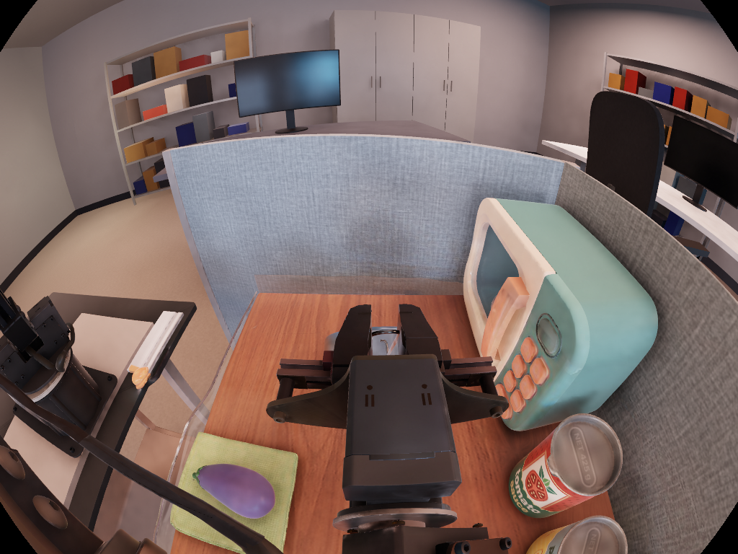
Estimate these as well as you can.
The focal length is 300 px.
What's the camera's distance to the tomato sauce can located at (539, 497)? Tell me briefly. 15.0 cm or so.
Along the viewing direction, how far away is the purple toy eggplant located at (238, 486)? Tell me briefly. Its depth is about 16.3 cm.
What's the depth of the teal toy microwave located at (531, 307) in this frame? Tell me briefly. Somewhere near 20.9 cm.
Of the spot at pixel (605, 312) and the spot at pixel (548, 177), which one is farther from the camera? Tell me briefly. It would be the spot at pixel (548, 177).
